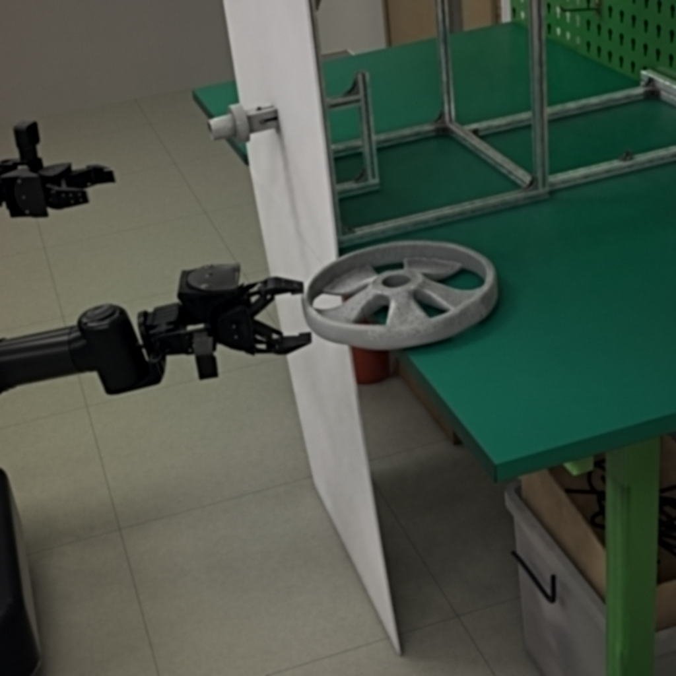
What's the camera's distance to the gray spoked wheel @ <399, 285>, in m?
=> 1.81m
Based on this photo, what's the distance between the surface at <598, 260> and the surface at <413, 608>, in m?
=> 0.93m
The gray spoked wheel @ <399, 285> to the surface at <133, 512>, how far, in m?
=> 1.29m
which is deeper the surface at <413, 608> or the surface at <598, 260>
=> The surface at <413, 608>
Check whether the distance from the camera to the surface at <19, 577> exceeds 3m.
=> Nope
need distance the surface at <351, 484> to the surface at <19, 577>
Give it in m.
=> 0.66m
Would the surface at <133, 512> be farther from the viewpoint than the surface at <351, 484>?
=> Yep
